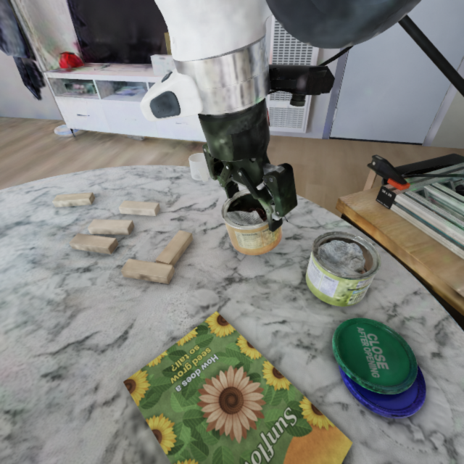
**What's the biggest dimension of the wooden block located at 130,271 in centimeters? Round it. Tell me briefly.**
The object referred to as the wooden block located at 130,271 is roughly 8 cm long.

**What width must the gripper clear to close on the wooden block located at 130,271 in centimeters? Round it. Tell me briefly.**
In reality, the wooden block located at 130,271 is 3 cm wide.

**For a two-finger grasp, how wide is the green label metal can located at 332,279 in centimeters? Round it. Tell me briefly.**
The green label metal can located at 332,279 measures 8 cm across.

